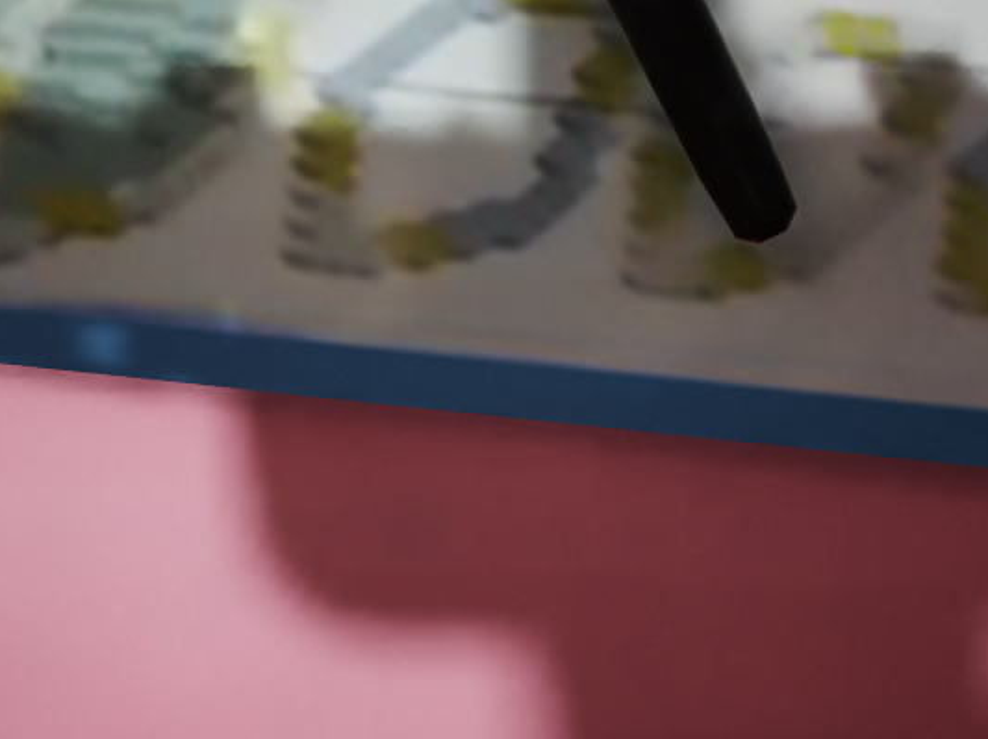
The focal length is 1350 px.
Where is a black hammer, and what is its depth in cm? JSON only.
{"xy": [714, 93], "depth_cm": 16.9}
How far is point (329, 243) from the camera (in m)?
0.18
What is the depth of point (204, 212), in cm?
18.2
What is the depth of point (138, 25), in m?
0.18
